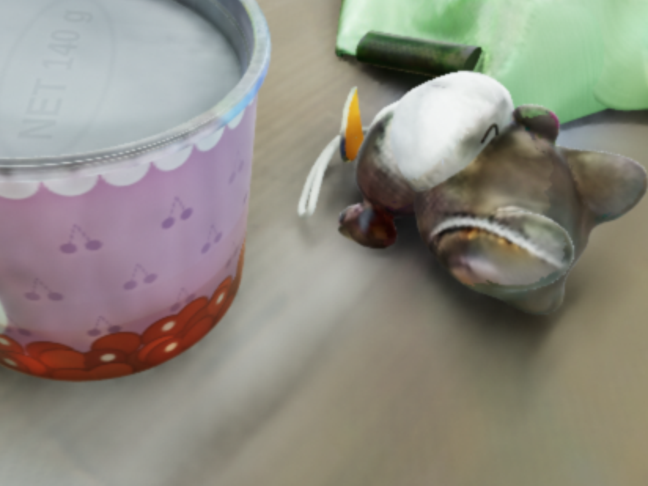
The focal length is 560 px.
how far between the surface at (353, 170) and the green cloth at (582, 40)

0.086m

hey which is further back, the surface at (161, 19) or the green cloth at (582, 40)

the green cloth at (582, 40)

I'd like the distance from the camera to the surface at (389, 321).

0.127m

Which one is closer to the lens, the surface at (353, 170) or the surface at (184, 467), in this image?

the surface at (184, 467)

Compare the depth of the surface at (55, 431) and the surface at (551, 298); which is closer to the camera?

the surface at (55, 431)

Quick one: depth of the surface at (606, 209)?

0.127m

